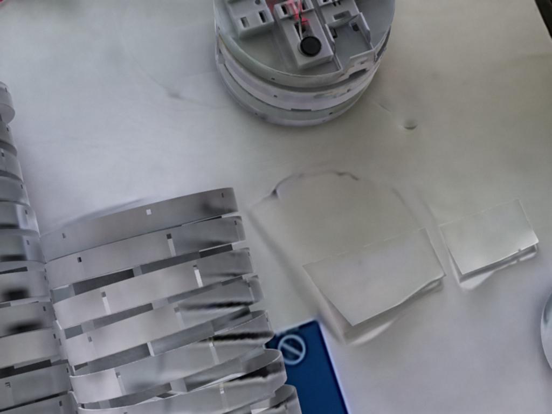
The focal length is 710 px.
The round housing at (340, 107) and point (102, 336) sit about 207 millimetres from each other.
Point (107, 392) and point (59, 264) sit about 66 millimetres from each other.
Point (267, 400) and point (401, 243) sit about 129 millimetres from each other.
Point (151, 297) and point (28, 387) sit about 71 millimetres from each other.
